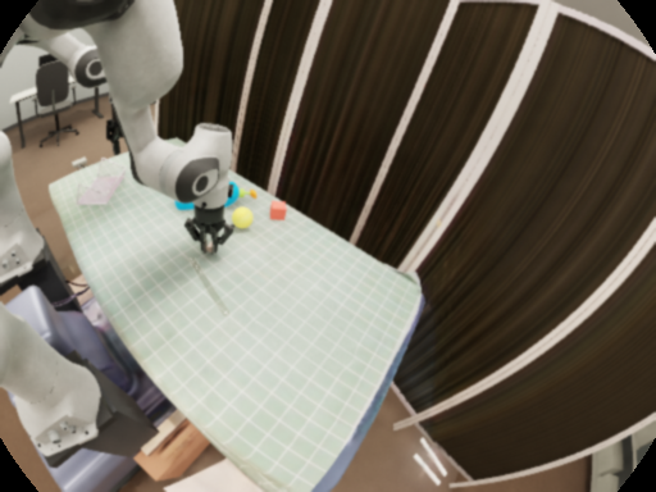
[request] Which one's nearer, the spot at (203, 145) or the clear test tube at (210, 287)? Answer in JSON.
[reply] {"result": "spot at (203, 145)"}
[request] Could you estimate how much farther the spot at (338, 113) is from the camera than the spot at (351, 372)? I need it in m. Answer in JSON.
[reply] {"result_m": 0.421}
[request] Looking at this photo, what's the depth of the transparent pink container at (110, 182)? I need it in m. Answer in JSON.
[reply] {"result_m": 0.741}
